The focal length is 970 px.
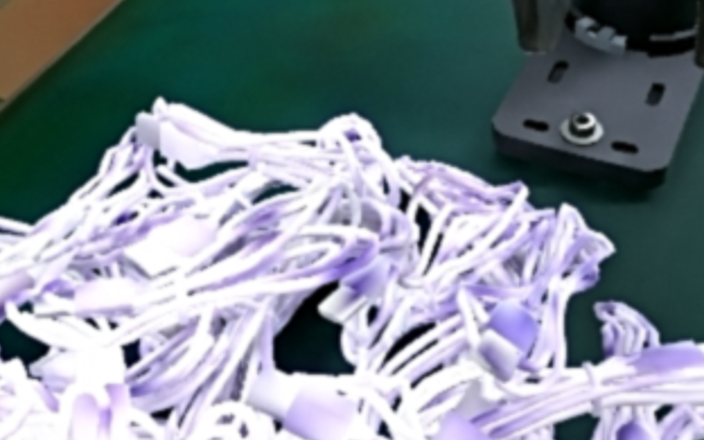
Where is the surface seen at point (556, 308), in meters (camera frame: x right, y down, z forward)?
(0.059, 0.025, 0.278)

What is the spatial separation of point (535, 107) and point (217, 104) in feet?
0.46

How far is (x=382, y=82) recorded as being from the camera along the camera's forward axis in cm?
42.9

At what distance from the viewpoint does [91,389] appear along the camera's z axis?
9.43 inches

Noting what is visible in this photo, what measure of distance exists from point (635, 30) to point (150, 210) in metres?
0.21

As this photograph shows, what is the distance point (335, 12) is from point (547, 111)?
0.447ft

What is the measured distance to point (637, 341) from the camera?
0.969ft

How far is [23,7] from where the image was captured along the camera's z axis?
6.144ft

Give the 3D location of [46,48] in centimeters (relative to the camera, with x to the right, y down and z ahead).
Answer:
(-56.3, -31.7, 177.2)

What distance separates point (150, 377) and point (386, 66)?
20.2cm

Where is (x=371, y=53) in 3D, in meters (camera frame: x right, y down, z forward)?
(0.009, -0.077, 0.445)

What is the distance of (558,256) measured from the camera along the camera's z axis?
301mm

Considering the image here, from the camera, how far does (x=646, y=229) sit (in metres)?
0.36

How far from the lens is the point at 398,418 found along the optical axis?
25.3 cm

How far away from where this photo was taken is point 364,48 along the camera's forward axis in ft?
1.47

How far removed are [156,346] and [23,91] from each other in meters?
0.20

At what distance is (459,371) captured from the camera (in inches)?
10.51

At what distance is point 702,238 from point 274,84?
7.66 inches
